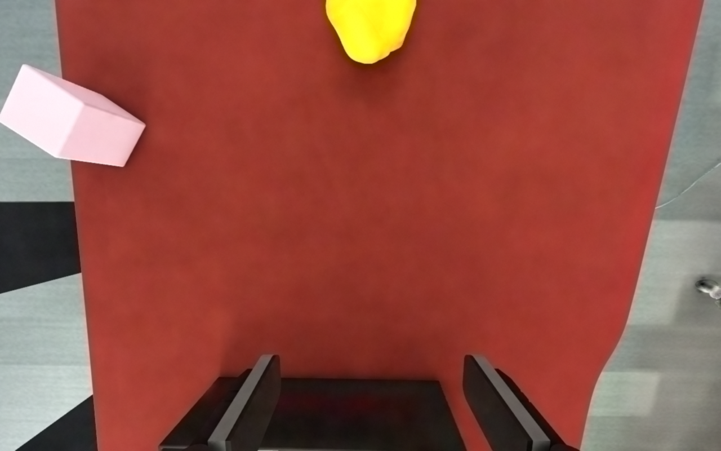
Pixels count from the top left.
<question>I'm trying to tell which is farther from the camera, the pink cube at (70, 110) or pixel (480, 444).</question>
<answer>Pixel (480, 444) is deeper.</answer>
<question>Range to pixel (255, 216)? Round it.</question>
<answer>Pixel (255, 216) sits about 22 centimetres away.</answer>
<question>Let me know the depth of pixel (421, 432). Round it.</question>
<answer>Looks like 19 centimetres.</answer>
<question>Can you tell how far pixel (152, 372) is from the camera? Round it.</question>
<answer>Somewhere near 24 centimetres.</answer>
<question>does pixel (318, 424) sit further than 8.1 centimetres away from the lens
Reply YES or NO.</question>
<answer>YES.</answer>
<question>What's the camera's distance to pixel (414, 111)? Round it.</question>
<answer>I'd estimate 21 centimetres.</answer>
